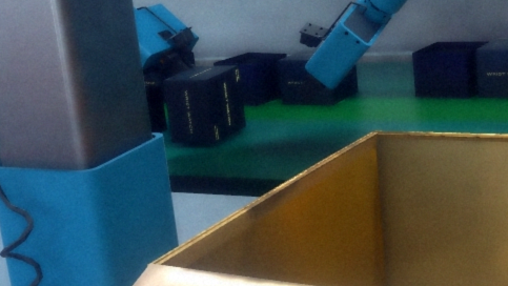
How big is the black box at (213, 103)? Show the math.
Physical size ~ 11.5 cm
Edges: (167, 109), (242, 100)
Size in the image = sqrt((242 - 167)**2 + (109 - 100)**2) = 76 px
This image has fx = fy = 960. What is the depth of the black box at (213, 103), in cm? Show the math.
Depth = focal length * physical size / size in the image = 960 * 11.5 / 76 = 145.3 cm
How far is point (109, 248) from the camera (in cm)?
95.2
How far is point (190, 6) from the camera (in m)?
1.994
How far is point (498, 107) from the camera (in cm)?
135.5
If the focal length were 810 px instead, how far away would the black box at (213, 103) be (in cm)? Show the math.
Depth = focal length * physical size / size in the image = 810 * 11.5 / 76 = 122.6 cm
